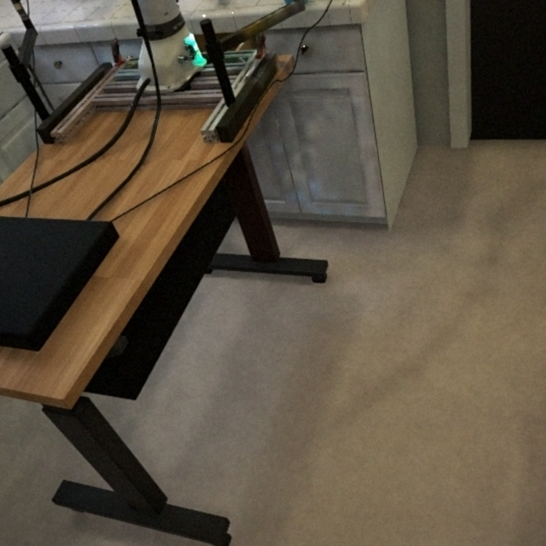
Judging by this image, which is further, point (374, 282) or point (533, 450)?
point (374, 282)

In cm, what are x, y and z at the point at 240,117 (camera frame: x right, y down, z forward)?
(-8.0, -38.9, 156.2)

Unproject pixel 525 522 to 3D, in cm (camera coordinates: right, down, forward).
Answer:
(65.2, 64.4, 156.7)

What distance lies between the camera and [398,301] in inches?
86.42

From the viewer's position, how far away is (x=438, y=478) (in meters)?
1.704

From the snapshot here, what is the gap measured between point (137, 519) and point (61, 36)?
5.478ft

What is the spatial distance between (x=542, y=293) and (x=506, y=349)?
27.1 centimetres

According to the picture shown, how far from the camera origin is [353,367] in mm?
2039

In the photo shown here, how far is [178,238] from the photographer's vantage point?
1.342m

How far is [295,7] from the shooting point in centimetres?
155.2

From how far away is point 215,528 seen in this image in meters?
1.658

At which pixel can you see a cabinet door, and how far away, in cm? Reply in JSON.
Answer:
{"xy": [337, 120], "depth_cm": 213.0}

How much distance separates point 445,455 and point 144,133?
122.6 centimetres

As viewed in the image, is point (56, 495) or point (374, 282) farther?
point (374, 282)

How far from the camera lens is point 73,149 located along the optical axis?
1.697 meters

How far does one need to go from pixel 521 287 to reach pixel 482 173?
2.187ft

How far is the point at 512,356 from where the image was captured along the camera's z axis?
6.309 ft

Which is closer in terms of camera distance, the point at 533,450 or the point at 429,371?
the point at 533,450
